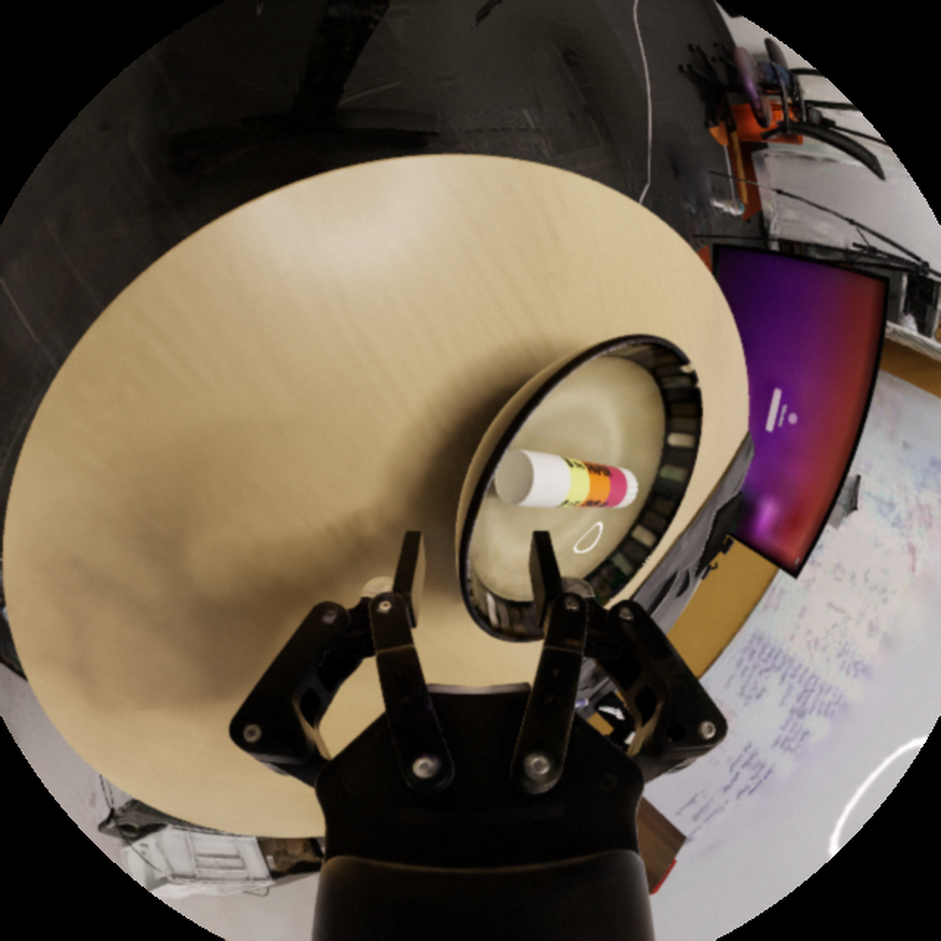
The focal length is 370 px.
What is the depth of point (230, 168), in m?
0.470
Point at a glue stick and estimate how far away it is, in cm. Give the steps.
Location: (618, 488)
Edges: (595, 507), (601, 464)
Size in the image = √((601 - 595)² + (507 - 464)²) = 43 px
Physical size ≈ 2.6 cm
Depth = focal length · physical size / size in the image = 370 · 2.6 / 43 = 22.4 cm
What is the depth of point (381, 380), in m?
0.160
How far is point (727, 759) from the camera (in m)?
0.795
